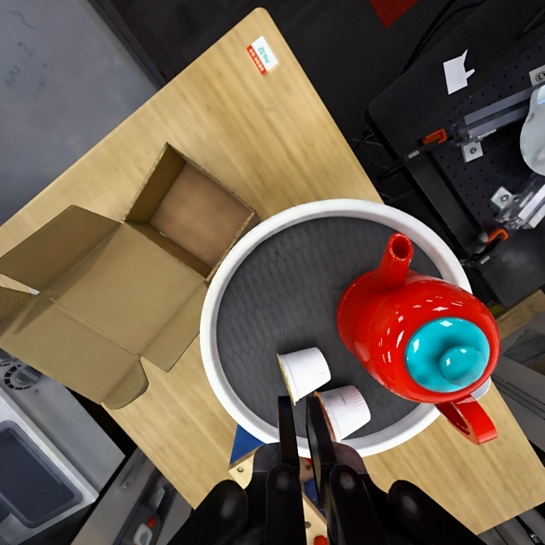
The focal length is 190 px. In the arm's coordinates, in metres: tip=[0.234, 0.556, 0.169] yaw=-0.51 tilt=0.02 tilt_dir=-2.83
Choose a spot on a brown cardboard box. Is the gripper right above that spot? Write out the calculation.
Brown cardboard box: pixel (102, 309)
Spot straight below the gripper: (286, 329)
Offset right in the image ≈ -0.268 m
Offset up in the image ≈ 0.002 m
Image right, in the arm's axes = (cos(yaw), sin(yaw)) = (cos(-0.51), sin(-0.51)) = (0.873, -0.488)
Image up, in the arm's axes = (-sin(yaw), cos(yaw)) = (0.488, 0.873)
Move = offset right * image right + offset up * image up = -0.268 * (0.873, -0.488) + 0.002 * (0.488, 0.873) = (-0.233, 0.133) m
New position = tip + move = (0.234, 0.556) + (-0.233, 0.133) = (0.001, 0.689) m
Distance to move = sqrt((-0.233)^2 + 0.133^2) = 0.268 m
Lined up (within 0.02 m)? 0.268 >= 0.02, so no
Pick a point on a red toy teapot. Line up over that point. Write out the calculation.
Red toy teapot: pixel (398, 301)
Spot straight below the gripper: (286, 329)
Offset right in the image ≈ 0.078 m
Offset up in the image ≈ 0.055 m
Image right, in the arm's axes = (cos(yaw), sin(yaw)) = (cos(-0.51), sin(-0.51)) = (0.873, -0.488)
Image up, in the arm's axes = (-sin(yaw), cos(yaw)) = (0.488, 0.873)
Move = offset right * image right + offset up * image up = 0.078 * (0.873, -0.488) + 0.055 * (0.488, 0.873) = (0.095, 0.010) m
New position = tip + move = (0.234, 0.556) + (0.095, 0.010) = (0.329, 0.566) m
Distance to move = sqrt(0.095^2 + 0.010^2) = 0.096 m
Lined up before the move (within 0.02 m)? 0.096 >= 0.02, so no
